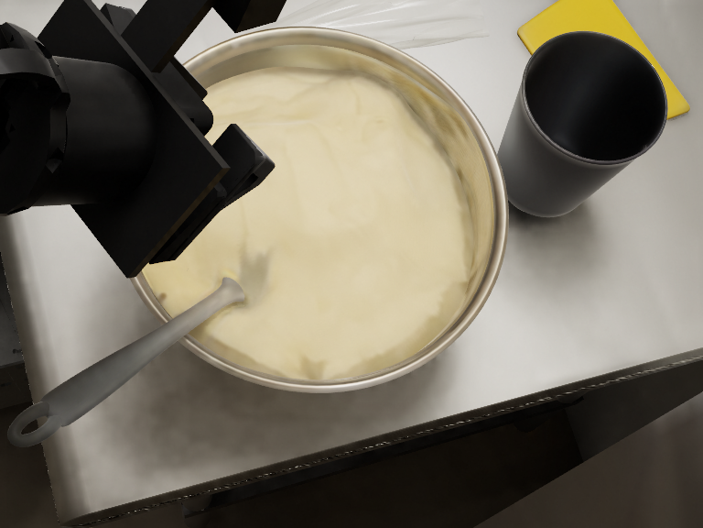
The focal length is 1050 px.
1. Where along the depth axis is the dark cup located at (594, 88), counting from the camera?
~73.0 centimeters
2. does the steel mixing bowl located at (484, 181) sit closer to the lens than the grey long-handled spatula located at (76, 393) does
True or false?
false
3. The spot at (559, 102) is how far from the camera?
~75.2 centimeters
